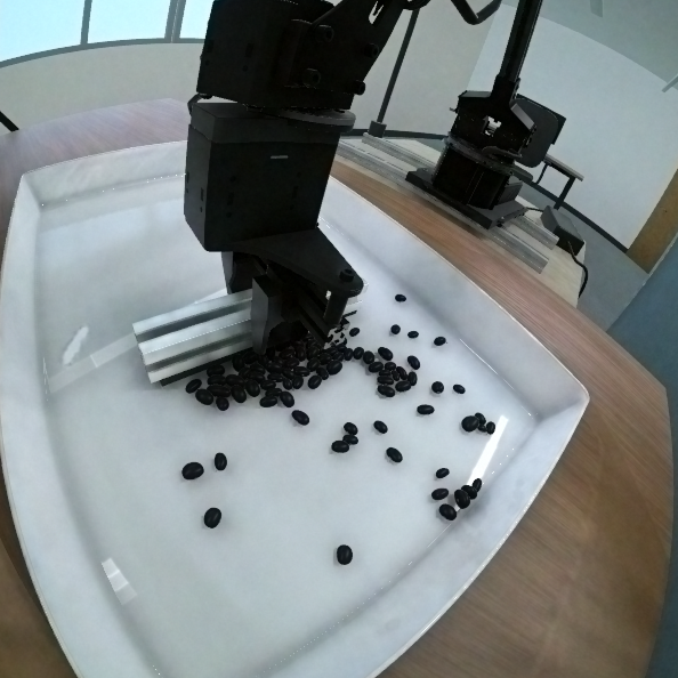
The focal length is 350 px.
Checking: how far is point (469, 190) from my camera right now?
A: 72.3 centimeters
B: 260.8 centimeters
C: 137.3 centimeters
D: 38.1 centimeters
D: 38.1 centimeters
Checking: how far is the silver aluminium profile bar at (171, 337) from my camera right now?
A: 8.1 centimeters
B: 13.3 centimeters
B: 13.3 centimeters
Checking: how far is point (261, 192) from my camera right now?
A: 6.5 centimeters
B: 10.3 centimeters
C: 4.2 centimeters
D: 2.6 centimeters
B: 10.3 centimeters
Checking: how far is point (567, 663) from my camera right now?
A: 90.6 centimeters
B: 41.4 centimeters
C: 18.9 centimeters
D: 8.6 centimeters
D: 8.6 centimeters
